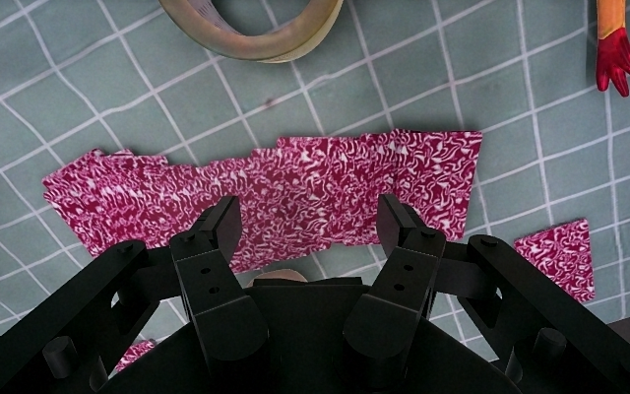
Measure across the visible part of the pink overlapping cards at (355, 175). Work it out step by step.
Physical size ≈ 8.7 cm
Edge pixels: (355, 137), (356, 245)
Apparent size = √((356 − 355)² + (245 − 137)²) = 108 px
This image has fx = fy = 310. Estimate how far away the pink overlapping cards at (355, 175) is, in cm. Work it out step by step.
Distance from the camera = focal length × physical size / apparent size = 310 × 8.7 / 108 = 25.0 cm
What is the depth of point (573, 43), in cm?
20.0
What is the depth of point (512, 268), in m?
0.09
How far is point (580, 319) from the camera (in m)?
0.07
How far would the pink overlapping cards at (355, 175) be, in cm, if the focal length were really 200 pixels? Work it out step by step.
Distance from the camera = focal length × physical size / apparent size = 200 × 8.7 / 108 = 16.1 cm
